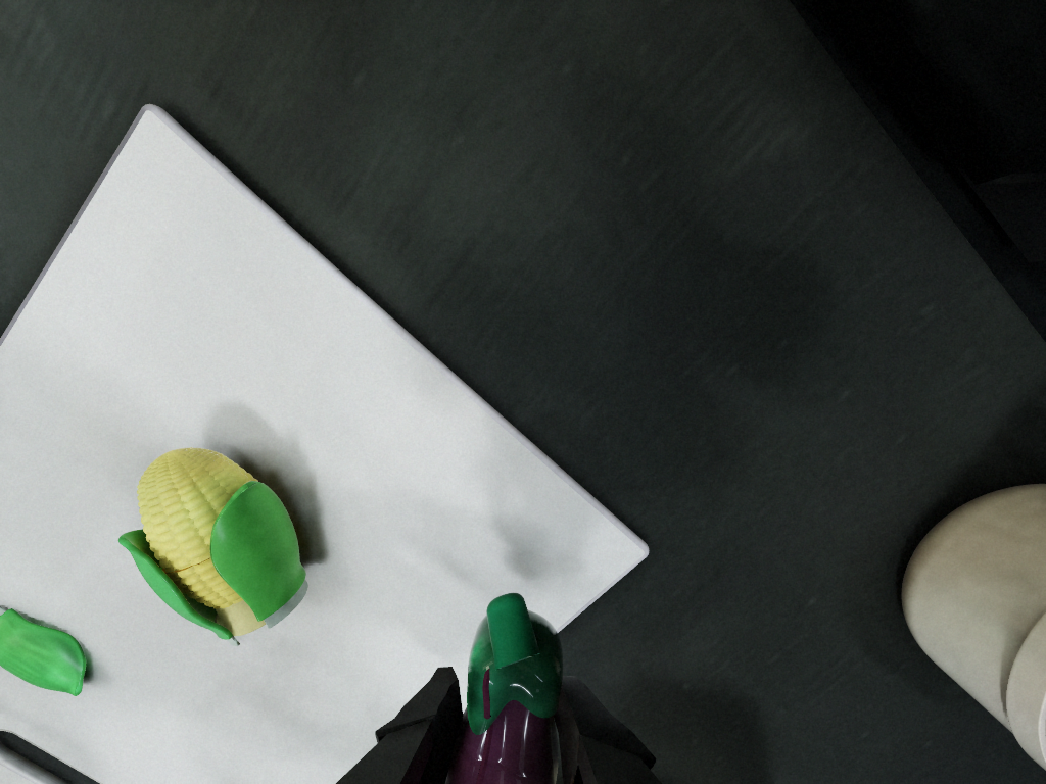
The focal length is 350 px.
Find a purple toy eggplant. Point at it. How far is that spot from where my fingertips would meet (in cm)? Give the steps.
Where the fingertips would meet: at (508, 681), depth: about 12.4 cm
Purple toy eggplant: at (526, 665), depth: about 9.6 cm
Ahead = object depth - fingertip depth = 9.6 - 12.4 = -2.8 cm
Right of the fingertips: about 0.6 cm
Down from the fingertips: about -2.8 cm
Total distance = sqrt(ahead^2 + right^2 + down^2) = sqrt((-2.8)^2 + 0.6^2 + (-2.8)^2) = 4.0 cm
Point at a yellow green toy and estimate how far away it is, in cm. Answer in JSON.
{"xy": [256, 550], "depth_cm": 13.3}
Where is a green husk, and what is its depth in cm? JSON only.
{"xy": [20, 645], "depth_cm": 16.8}
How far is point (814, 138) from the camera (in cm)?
13.7
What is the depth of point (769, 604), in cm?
18.0
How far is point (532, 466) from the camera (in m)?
0.159
